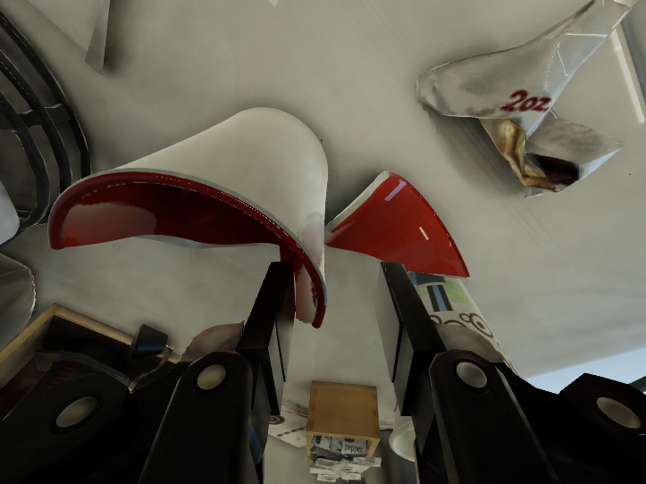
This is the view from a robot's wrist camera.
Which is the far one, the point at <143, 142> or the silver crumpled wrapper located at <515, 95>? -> point at <143, 142>
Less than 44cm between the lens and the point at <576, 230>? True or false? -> True
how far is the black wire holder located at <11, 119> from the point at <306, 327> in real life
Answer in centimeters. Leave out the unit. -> 25.8
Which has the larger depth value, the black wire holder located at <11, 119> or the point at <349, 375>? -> point at <349, 375>
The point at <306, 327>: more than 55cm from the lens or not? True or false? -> False
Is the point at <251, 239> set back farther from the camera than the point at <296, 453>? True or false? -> False
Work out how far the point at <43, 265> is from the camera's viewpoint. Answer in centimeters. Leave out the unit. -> 25.9
